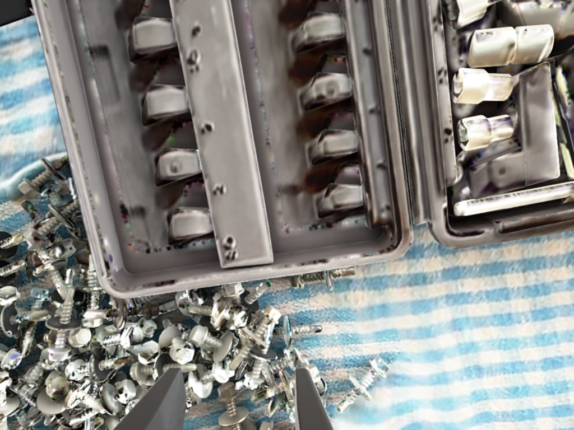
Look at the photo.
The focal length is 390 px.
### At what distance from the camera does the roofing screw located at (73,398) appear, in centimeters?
Around 17.2 centimeters.

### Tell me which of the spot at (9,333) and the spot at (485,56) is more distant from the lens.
Probably the spot at (9,333).

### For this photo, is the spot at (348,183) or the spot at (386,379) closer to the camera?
Closer: the spot at (348,183)

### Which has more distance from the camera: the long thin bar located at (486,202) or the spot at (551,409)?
The spot at (551,409) lies farther out.

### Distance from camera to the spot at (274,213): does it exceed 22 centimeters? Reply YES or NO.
NO

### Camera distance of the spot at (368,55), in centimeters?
That's 14.8 centimeters.

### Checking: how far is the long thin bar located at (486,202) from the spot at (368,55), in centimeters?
I'd say 7.3 centimeters.

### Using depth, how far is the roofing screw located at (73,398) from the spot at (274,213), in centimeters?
approx 12.0 centimeters

